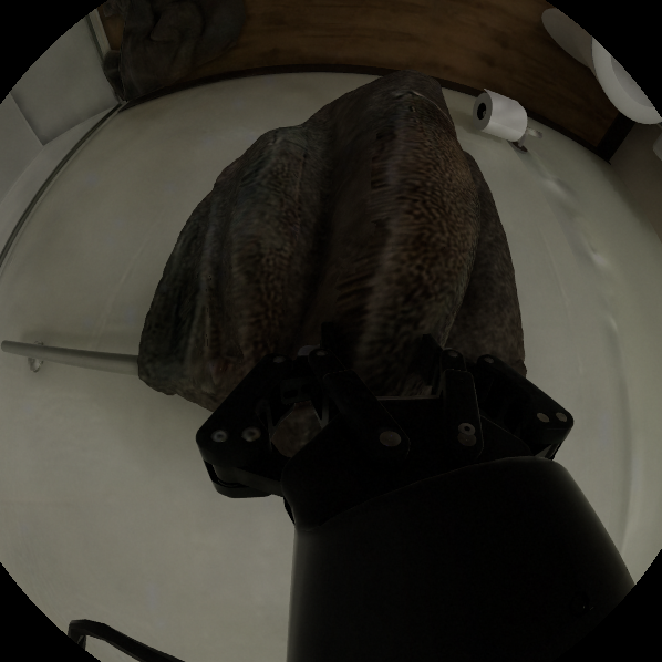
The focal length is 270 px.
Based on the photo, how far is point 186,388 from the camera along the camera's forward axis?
0.188 meters

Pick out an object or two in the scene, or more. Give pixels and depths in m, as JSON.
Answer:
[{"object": "crumpled bath mat", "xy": [154, 74], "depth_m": 0.550}, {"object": "toilet roll", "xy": [505, 114], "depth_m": 0.394}]

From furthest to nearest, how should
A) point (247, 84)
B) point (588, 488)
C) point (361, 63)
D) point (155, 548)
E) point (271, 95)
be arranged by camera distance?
1. point (361, 63)
2. point (247, 84)
3. point (271, 95)
4. point (588, 488)
5. point (155, 548)

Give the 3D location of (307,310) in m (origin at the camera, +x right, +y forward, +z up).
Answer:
(-0.018, 0.208, 0.016)

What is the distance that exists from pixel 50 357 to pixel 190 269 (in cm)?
21.1

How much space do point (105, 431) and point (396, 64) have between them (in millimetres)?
1285

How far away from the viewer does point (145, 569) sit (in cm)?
18.1

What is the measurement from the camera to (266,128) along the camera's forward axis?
17.94 inches

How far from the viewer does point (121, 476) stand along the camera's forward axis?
0.223 m

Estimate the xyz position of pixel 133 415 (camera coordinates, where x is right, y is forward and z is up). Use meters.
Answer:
(-0.230, 0.252, -0.099)

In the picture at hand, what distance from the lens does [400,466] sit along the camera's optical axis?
0.224ft

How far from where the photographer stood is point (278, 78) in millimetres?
605

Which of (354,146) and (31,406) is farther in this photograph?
(31,406)

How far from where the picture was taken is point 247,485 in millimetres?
75

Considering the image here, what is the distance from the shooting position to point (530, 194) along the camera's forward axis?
1.365ft

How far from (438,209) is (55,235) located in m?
0.726

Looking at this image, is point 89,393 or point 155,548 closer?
point 155,548

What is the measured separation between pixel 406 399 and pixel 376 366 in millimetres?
51
